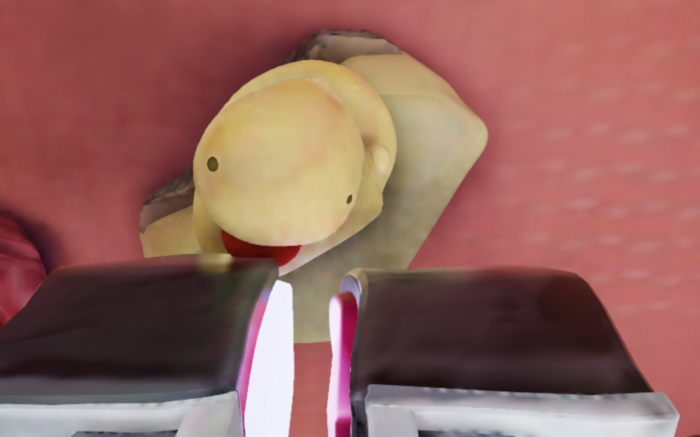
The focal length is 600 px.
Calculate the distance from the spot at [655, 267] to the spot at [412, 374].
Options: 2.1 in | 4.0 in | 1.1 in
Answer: 4.0 in
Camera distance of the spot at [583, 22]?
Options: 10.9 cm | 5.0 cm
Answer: 10.9 cm
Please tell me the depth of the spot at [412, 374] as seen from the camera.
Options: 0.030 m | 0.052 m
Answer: 0.052 m
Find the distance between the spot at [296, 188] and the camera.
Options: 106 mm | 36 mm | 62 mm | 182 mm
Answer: 62 mm
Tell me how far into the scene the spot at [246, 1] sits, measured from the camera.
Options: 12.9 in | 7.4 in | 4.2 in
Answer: 4.2 in
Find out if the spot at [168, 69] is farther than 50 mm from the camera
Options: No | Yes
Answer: Yes
